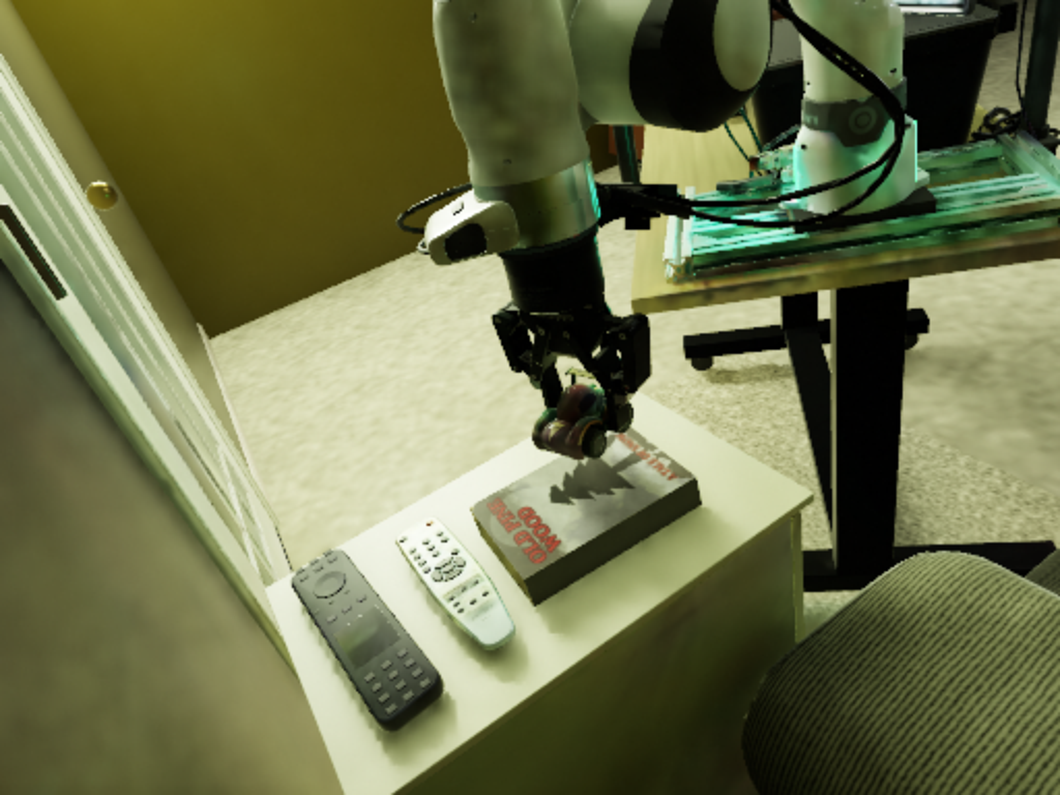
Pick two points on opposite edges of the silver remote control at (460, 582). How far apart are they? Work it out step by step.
Physical span ≈ 4.6 cm
Opposite edges: (435, 602), (482, 567)
Span in pixels = √((482 − 435)² + (602 − 567)²) = 59 px
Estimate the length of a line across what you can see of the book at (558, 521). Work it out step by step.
Physical span ≈ 17.3 cm
Opposite edges: (498, 558), (667, 455)
Span in pixels = √((667 − 498)² + (558 − 455)²) = 198 px
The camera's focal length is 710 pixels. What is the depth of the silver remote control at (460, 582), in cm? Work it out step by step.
Distance = focal length × physical span ÷ span in pixels = 710 × 4.6 ÷ 59 = 55.4 cm
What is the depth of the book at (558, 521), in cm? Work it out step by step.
Distance = focal length × physical span ÷ span in pixels = 710 × 17.3 ÷ 198 = 62.0 cm
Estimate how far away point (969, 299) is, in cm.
207.4
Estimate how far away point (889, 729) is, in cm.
49.7
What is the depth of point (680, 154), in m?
1.457
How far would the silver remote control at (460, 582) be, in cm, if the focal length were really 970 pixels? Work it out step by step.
Distance = focal length × physical span ÷ span in pixels = 970 × 4.6 ÷ 59 = 75.6 cm
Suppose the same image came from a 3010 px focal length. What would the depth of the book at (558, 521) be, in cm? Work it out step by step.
Distance = focal length × physical span ÷ span in pixels = 3010 × 17.3 ÷ 198 = 263.0 cm
